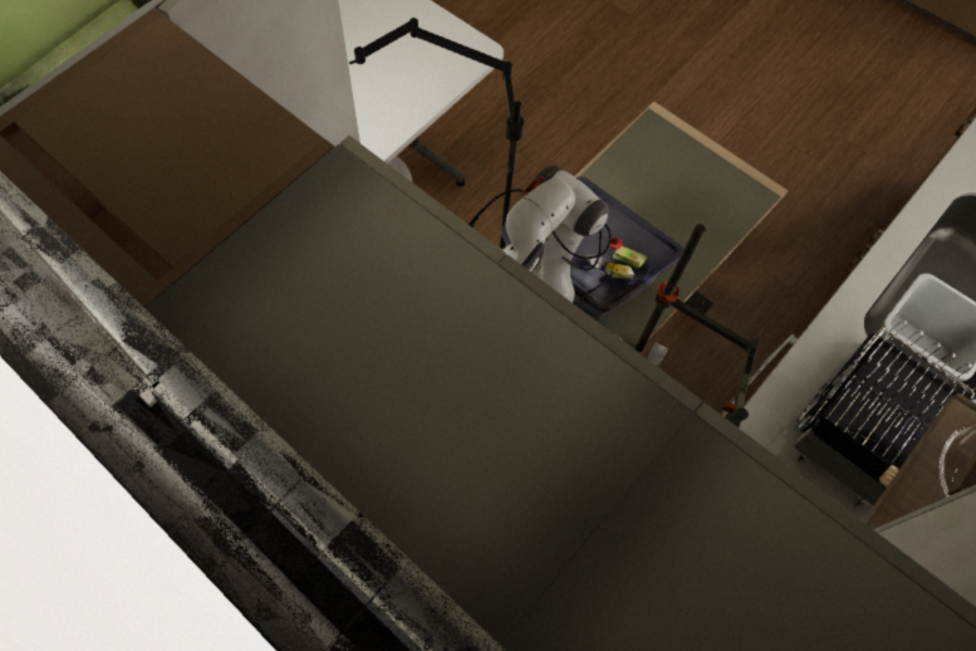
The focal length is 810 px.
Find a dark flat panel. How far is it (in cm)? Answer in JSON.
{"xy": [683, 395], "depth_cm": 95.2}
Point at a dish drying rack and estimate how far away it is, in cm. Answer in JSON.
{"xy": [888, 409], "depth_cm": 230.1}
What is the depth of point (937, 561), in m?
1.290
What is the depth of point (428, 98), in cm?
318.4
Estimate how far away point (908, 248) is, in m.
2.638
